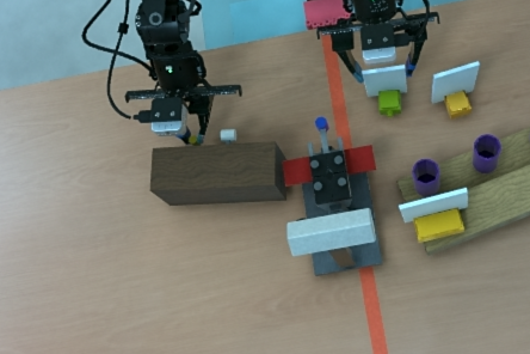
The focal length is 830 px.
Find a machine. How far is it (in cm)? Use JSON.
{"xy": [322, 233], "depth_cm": 98.7}
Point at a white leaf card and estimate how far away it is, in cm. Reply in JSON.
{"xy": [377, 80], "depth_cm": 118.8}
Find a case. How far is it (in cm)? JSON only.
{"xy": [263, 160], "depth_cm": 113.9}
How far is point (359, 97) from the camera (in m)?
1.251
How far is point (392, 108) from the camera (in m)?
1.218
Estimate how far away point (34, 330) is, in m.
1.189
